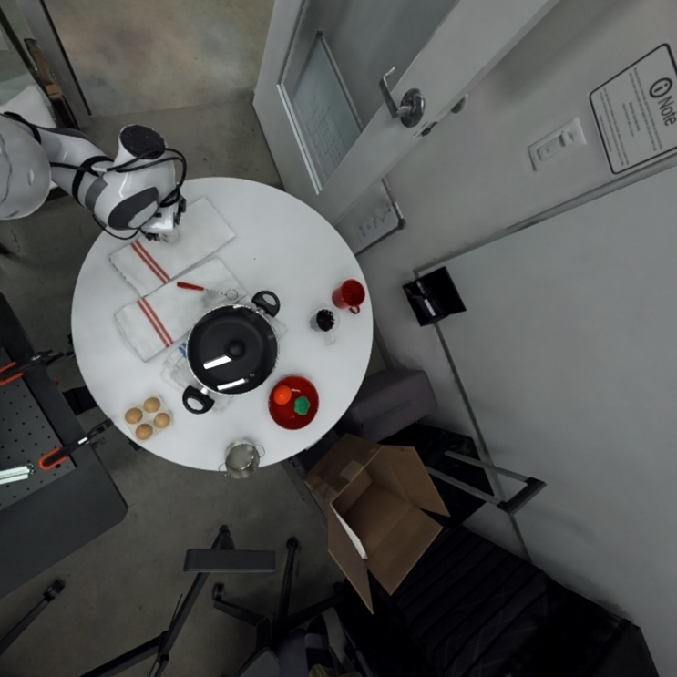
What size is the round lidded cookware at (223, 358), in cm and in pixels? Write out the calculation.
True size ~ 24.4 cm
Opposite edges: (199, 383), (265, 317)
Apparent size = sqrt((265 - 199)**2 + (383 - 317)**2) = 93 px
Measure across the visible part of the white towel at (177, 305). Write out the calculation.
True size ~ 35.0 cm
Opposite edges: (124, 341), (229, 271)
Apparent size = sqrt((229 - 124)**2 + (341 - 271)**2) = 126 px
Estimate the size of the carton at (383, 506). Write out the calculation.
True size ~ 35.6 cm
Opposite edges: (327, 546), (429, 475)
Apparent size = sqrt((429 - 327)**2 + (546 - 475)**2) = 124 px
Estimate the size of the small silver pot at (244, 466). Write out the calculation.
True size ~ 10.0 cm
Opposite edges: (224, 454), (257, 467)
Apparent size = sqrt((257 - 224)**2 + (467 - 454)**2) = 35 px
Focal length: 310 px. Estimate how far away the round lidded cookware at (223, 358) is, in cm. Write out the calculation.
Distance from the camera = focal length * true size / apparent size = 310 * 24.4 / 93 = 81.3 cm
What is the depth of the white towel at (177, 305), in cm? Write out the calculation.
Distance from the camera = focal length * true size / apparent size = 310 * 35.0 / 126 = 86.1 cm
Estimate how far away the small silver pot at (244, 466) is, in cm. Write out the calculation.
Distance from the camera = focal length * true size / apparent size = 310 * 10.0 / 35 = 88.6 cm
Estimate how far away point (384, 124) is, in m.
1.00
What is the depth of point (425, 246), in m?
1.29
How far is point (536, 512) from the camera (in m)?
1.27
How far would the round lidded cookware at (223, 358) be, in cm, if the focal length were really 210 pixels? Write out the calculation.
Distance from the camera = focal length * true size / apparent size = 210 * 24.4 / 93 = 55.1 cm
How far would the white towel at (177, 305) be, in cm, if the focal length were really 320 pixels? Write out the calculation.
Distance from the camera = focal length * true size / apparent size = 320 * 35.0 / 126 = 88.9 cm
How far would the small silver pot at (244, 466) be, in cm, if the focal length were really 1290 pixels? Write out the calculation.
Distance from the camera = focal length * true size / apparent size = 1290 * 10.0 / 35 = 368.6 cm
